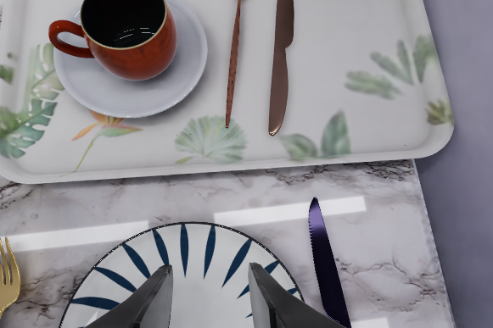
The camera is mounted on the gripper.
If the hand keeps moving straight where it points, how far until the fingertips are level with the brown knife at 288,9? 0.299 m
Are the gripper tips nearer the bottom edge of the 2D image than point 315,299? no
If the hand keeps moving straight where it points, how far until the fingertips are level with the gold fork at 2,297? 0.057 m
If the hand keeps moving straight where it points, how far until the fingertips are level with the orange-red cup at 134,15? 0.265 m
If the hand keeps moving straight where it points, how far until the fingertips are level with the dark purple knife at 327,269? 0.071 m
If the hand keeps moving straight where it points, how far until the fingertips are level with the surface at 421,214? 0.111 m
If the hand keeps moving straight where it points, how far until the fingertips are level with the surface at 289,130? 0.182 m
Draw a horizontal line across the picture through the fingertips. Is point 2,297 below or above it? below
